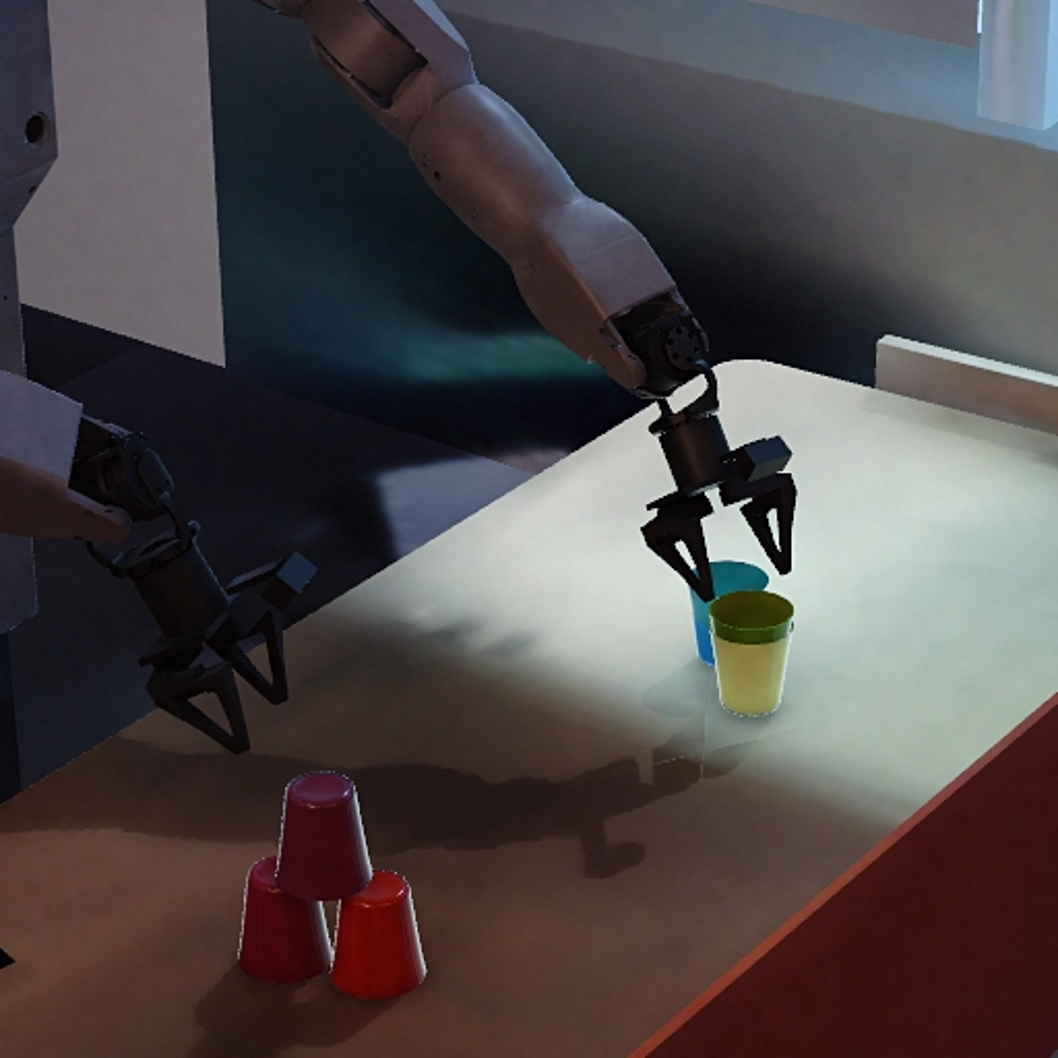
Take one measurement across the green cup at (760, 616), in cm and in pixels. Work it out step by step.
Physical size ≈ 7.4 cm
Endpoints: (710, 616), (792, 616)
Size in the image = 792 - 710 = 82 px
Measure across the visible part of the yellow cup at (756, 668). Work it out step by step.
Physical size ≈ 6.3 cm
Endpoints: (714, 668), (784, 668)
Size in the image = 784 - 714 = 70 px
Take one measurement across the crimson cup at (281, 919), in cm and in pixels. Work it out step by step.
Physical size ≈ 6.4 cm
Endpoints: (243, 919), (324, 919)
Size in the image = 324 - 243 = 81 px
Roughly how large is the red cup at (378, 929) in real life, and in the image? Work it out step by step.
Physical size ≈ 10.1 cm
Endpoints: (378, 870), (378, 999)
Size in the image = 999 - 870 = 129 px
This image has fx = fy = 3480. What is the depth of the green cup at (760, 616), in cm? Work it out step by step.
Distance = focal length · physical size / size in the image = 3480 · 7.4 / 82 = 314.0 cm
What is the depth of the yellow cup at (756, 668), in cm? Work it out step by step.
Distance = focal length · physical size / size in the image = 3480 · 6.3 / 70 = 313.2 cm
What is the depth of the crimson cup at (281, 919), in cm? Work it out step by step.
Distance = focal length · physical size / size in the image = 3480 · 6.4 / 81 = 275.0 cm
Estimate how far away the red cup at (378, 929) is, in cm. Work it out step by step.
Distance = focal length · physical size / size in the image = 3480 · 10.1 / 129 = 272.5 cm
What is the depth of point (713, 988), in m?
2.08
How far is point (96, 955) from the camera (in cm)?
281.0
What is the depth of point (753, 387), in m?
3.83
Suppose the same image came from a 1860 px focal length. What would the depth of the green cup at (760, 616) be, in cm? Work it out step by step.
Distance = focal length · physical size / size in the image = 1860 · 7.4 / 82 = 167.9 cm
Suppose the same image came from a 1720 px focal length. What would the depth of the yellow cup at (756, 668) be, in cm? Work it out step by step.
Distance = focal length · physical size / size in the image = 1720 · 6.3 / 70 = 154.8 cm
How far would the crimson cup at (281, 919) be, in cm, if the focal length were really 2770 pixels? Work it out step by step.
Distance = focal length · physical size / size in the image = 2770 · 6.4 / 81 = 218.9 cm
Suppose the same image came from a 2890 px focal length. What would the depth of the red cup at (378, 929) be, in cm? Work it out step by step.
Distance = focal length · physical size / size in the image = 2890 · 10.1 / 129 = 226.3 cm
